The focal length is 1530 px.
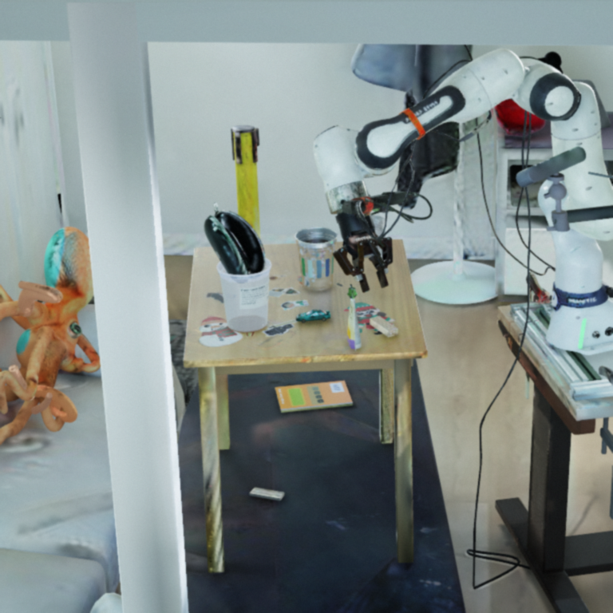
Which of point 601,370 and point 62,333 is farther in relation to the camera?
point 62,333

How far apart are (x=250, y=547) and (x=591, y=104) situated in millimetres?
1250

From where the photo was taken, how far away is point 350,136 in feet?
10.755

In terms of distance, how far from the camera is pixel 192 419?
4021 millimetres

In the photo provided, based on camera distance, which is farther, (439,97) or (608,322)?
(608,322)

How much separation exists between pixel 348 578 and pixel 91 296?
4.057 ft

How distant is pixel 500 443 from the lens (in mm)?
4655

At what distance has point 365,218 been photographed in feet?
10.655

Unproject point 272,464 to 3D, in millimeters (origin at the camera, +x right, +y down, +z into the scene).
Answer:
(-84, 392, 3802)

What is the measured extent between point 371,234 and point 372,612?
2.653ft

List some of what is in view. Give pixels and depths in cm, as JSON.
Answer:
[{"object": "silver cup", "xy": [320, 278], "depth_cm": 342.4}, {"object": "orange book", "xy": [318, 400], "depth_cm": 407.9}, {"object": "black case", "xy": [242, 251], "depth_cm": 326.5}, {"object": "barrier post", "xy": [246, 205], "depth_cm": 445.6}, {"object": "clear plastic container", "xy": [251, 295], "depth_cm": 321.2}]

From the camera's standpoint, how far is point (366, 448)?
12.650 ft

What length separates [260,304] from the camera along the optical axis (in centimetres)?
323.3

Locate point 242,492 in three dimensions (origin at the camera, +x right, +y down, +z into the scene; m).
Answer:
(-0.155, 0.449, 3.685)

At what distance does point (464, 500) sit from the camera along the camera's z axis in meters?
4.366

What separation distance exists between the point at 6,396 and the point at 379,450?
3.398ft

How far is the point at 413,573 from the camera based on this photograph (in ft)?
11.031

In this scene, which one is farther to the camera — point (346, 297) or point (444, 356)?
point (444, 356)
